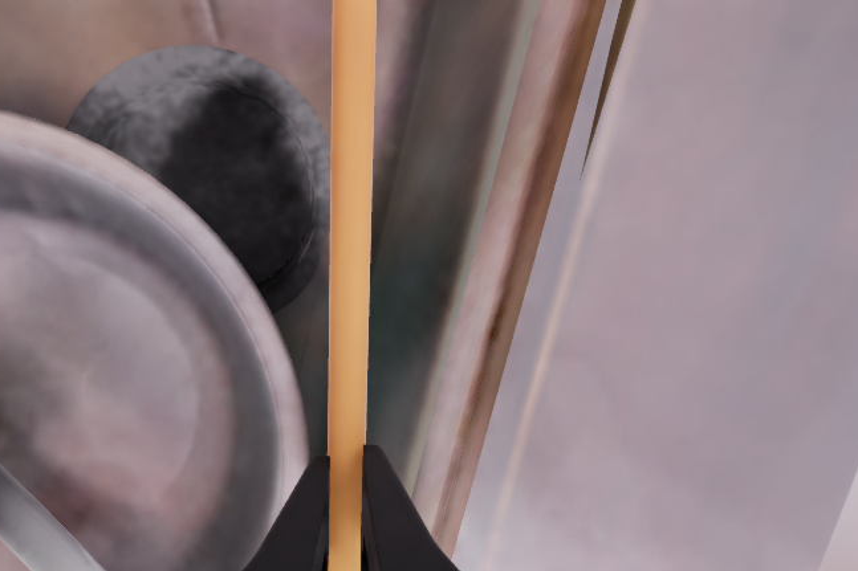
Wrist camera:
The cleaver near (x=11, y=500) lies roughly 29.6 centimeters from the fingertips.
